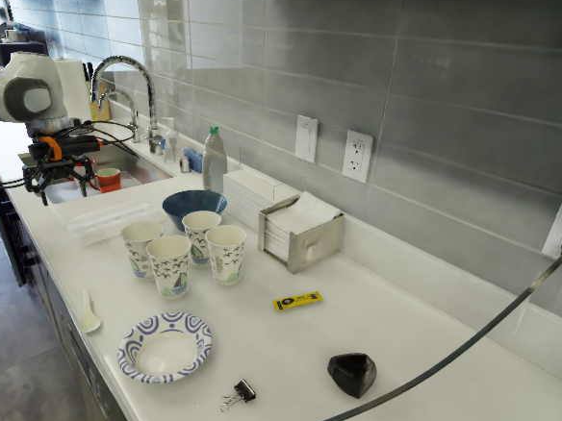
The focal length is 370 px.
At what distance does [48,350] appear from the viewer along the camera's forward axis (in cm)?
169.7

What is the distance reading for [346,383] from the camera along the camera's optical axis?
1.912 feet

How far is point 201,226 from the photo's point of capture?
903 millimetres

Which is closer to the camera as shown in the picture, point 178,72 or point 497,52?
point 497,52

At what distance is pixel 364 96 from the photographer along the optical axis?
0.809m

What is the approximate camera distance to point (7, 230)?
5.911 feet

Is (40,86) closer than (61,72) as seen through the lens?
Yes

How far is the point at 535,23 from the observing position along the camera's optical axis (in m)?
0.550

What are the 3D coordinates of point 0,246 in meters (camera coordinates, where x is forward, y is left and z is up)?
(2.403, 1.804, -0.232)

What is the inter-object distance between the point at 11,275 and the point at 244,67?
1.965 metres

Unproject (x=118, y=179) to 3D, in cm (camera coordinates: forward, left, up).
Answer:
(153.4, 66.9, 12.9)

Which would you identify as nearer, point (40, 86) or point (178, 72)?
point (40, 86)

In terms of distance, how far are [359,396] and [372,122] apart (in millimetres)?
543

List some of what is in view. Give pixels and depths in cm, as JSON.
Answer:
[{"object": "paper cup", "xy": [151, 230], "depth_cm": 84.1}, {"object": "patterned paper bowl", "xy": [161, 349], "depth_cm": 65.8}, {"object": "metal napkin holder", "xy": [302, 248], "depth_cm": 85.5}]

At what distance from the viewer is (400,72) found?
0.731 metres

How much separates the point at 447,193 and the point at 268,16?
25.08 inches

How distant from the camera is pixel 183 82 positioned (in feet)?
4.533

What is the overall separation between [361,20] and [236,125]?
54.9 cm
